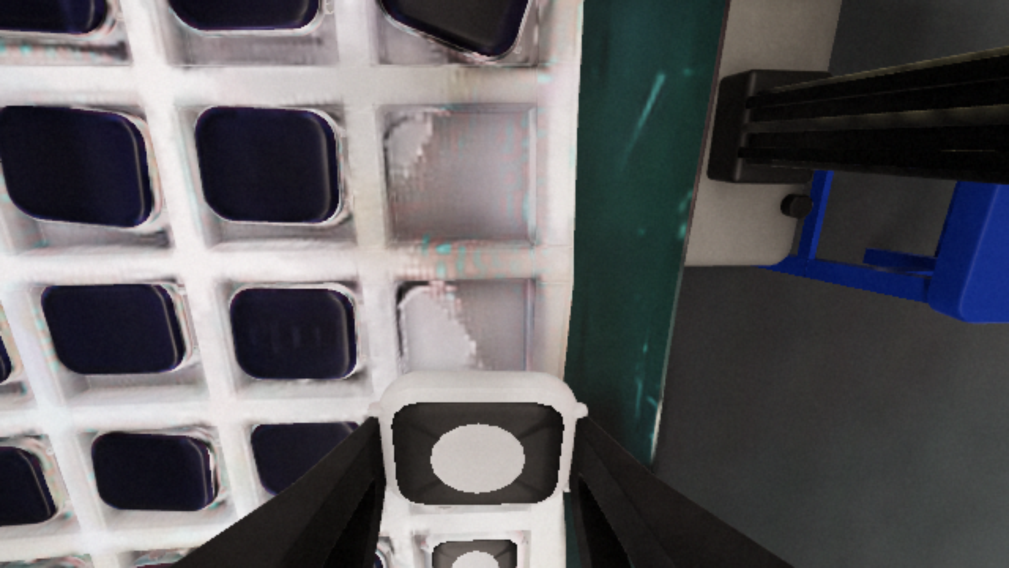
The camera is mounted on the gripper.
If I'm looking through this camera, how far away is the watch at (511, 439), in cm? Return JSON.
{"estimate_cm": 10.0}
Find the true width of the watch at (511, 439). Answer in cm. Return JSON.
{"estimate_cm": 4.3}
